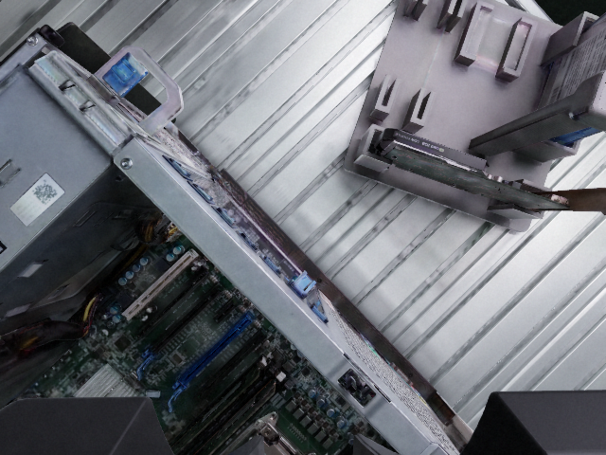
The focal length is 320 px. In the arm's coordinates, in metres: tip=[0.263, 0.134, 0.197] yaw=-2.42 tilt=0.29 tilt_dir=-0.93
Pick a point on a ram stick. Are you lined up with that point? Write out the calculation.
Ram stick: at (240, 415)
Where the gripper would land: (299, 318)
Gap right in the image ≈ -0.055 m
Gap up in the image ≈ -0.082 m
Image right, in the arm's axes = (cos(yaw), sin(yaw)) = (cos(-2.42), sin(-2.42)) = (-0.751, -0.661)
Image up, in the arm's axes = (-sin(yaw), cos(yaw)) = (0.661, -0.751)
Move = gap right × image right + gap up × image up = -0.055 × (-0.751, -0.661) + (-0.082) × (0.661, -0.751) = (-0.013, 0.098) m
New position = tip + move = (0.263, 0.134) + (-0.013, 0.098) = (0.250, 0.232) m
Distance to move = √((-0.013)² + 0.098²) = 0.099 m
Lined up (within 0.02 m)? 0.099 ≥ 0.02, so no
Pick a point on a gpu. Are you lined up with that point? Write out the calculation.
Gpu: at (439, 163)
Where the gripper would land: (299, 318)
Gap right in the image ≈ 0.112 m
Gap up in the image ≈ 0.140 m
Image right, in the arm's axes = (cos(yaw), sin(yaw)) = (cos(-2.42), sin(-2.42)) = (-0.751, -0.661)
Image up, in the arm's axes = (-sin(yaw), cos(yaw)) = (0.661, -0.751)
Move = gap right × image right + gap up × image up = 0.112 × (-0.751, -0.661) + 0.140 × (0.661, -0.751) = (0.008, -0.179) m
New position = tip + move = (0.263, 0.134) + (0.008, -0.179) = (0.271, -0.045) m
Distance to move = √(0.008² + (-0.179)²) = 0.179 m
Lined up (within 0.02 m)? 0.179 ≥ 0.02, so no
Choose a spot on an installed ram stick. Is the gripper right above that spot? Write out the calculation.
Installed ram stick: at (199, 424)
Where the gripper would land: (299, 318)
Gap right in the image ≈ -0.095 m
Gap up in the image ≈ -0.092 m
Image right, in the arm's axes = (cos(yaw), sin(yaw)) = (cos(-2.42), sin(-2.42)) = (-0.751, -0.661)
Image up, in the arm's axes = (-sin(yaw), cos(yaw)) = (0.661, -0.751)
Move = gap right × image right + gap up × image up = -0.095 × (-0.751, -0.661) + (-0.092) × (0.661, -0.751) = (0.011, 0.132) m
New position = tip + move = (0.263, 0.134) + (0.011, 0.132) = (0.274, 0.266) m
Distance to move = √(0.011² + 0.132²) = 0.132 m
Lined up (within 0.02 m)? 0.132 ≥ 0.02, so no
